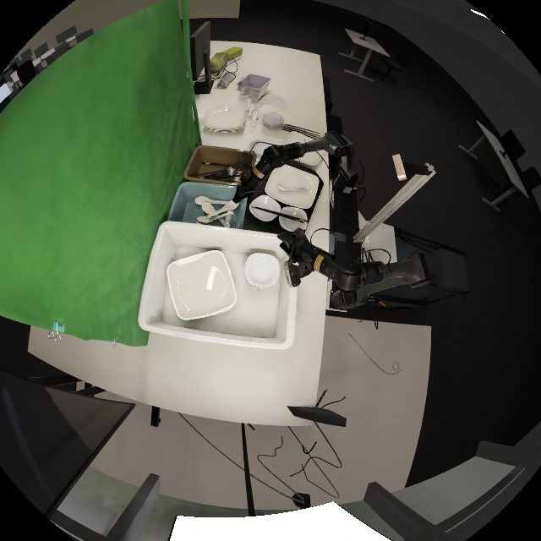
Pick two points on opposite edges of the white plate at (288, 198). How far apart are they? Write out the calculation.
Real size ≈ 24.2 cm
Edges: (268, 177), (316, 195)
Size in pixels = sqrt((316 - 268)^2 + (195 - 177)^2) = 51 px
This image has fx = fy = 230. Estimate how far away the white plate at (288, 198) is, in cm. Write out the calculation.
Depth = focal length * real size / size in pixels = 230 * 24.2 / 51 = 109.1 cm
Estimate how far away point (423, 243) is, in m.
1.133
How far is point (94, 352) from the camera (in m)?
0.714
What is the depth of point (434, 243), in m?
1.167
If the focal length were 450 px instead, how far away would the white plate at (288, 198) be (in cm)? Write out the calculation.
Depth = focal length * real size / size in pixels = 450 * 24.2 / 51 = 213.5 cm
